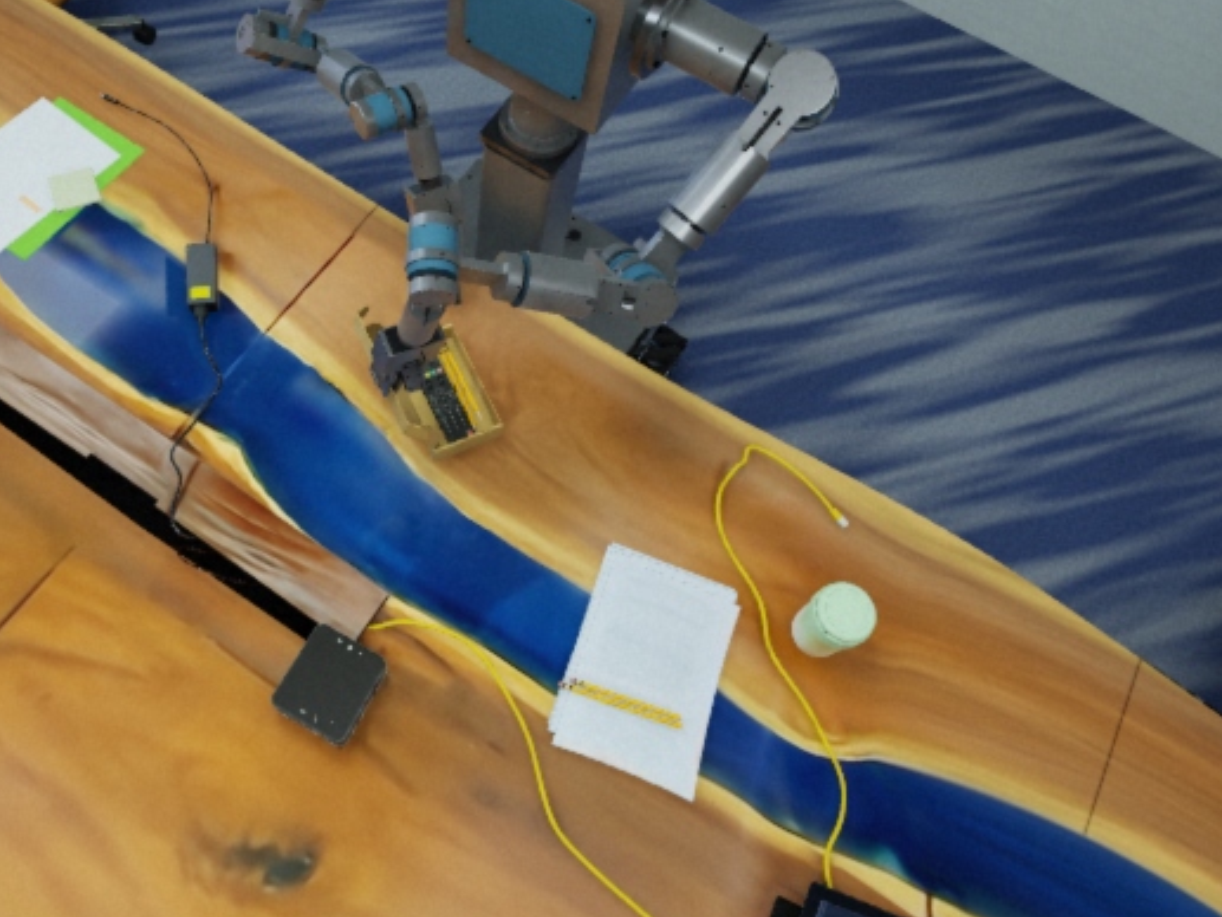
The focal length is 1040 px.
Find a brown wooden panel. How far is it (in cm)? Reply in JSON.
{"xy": [5, 358], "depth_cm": 169.5}
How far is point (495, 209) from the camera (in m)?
1.900
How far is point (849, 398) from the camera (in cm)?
260.8
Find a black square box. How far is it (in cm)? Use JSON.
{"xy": [320, 700], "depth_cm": 143.3}
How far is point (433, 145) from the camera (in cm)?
161.0
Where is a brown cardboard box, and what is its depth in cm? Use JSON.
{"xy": [414, 421], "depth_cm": 163.4}
